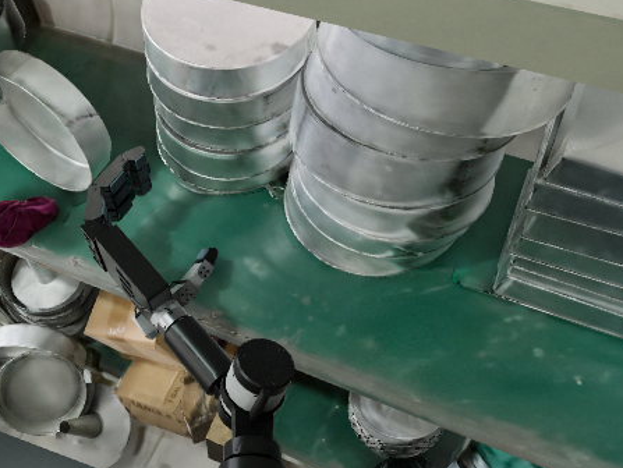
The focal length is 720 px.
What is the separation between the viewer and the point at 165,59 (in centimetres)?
93.5

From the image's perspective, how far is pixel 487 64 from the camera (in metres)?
0.769

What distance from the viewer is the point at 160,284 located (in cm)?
87.3

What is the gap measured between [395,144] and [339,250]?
23.7 cm

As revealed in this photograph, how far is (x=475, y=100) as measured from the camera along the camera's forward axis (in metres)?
0.804

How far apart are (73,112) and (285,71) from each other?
0.297 meters

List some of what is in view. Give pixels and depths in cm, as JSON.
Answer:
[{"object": "rectangular tin", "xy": [586, 245], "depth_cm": 95.4}, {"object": "silver round cake pan", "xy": [25, 102], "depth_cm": 109.2}, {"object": "purple cloth", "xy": [16, 229], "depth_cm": 107.7}]

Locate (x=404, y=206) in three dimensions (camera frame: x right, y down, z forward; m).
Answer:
(0.108, -0.033, 0.943)

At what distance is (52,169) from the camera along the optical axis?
3.787 feet

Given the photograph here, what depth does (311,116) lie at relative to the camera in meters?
0.921

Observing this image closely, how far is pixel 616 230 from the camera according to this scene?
91.8 cm

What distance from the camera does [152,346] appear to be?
1.438 meters

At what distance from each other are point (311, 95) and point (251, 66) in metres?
0.085

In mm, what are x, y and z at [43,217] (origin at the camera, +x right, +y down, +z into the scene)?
(-425, -27, 1092)
